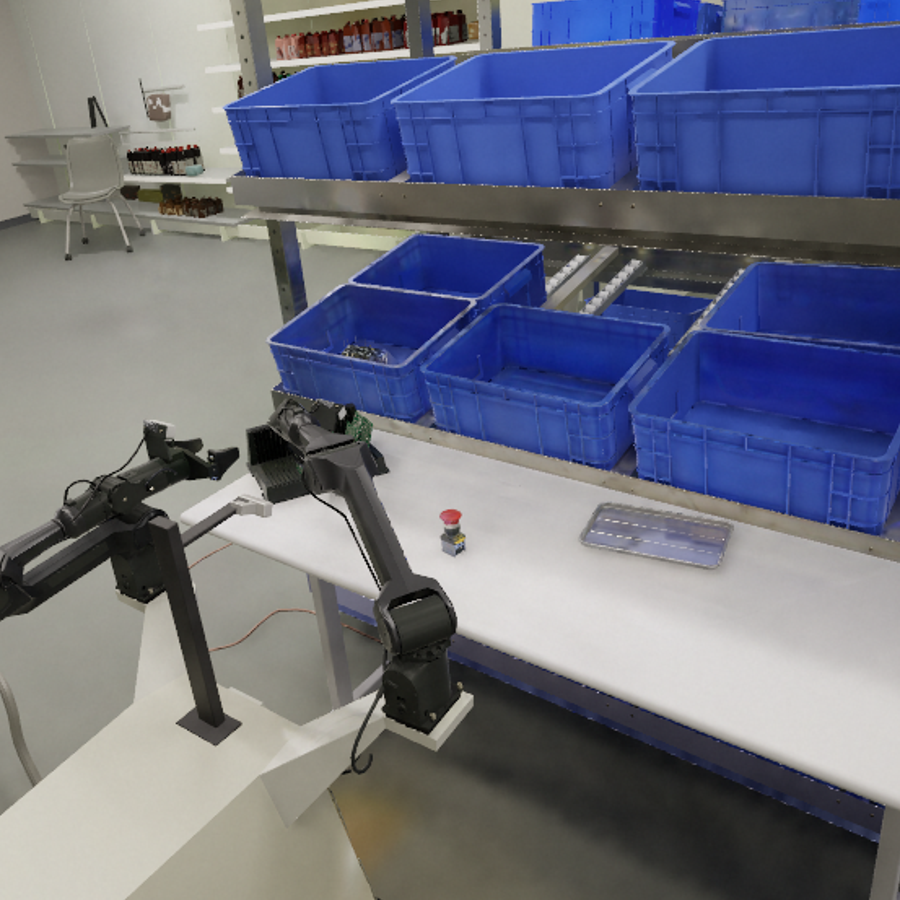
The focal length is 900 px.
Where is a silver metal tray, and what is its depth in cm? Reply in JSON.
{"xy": [661, 528], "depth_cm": 158.7}
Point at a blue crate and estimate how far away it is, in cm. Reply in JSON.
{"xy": [463, 126], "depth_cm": 160.2}
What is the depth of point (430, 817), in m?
1.99
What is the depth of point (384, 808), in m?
2.02
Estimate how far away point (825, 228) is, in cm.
129.8
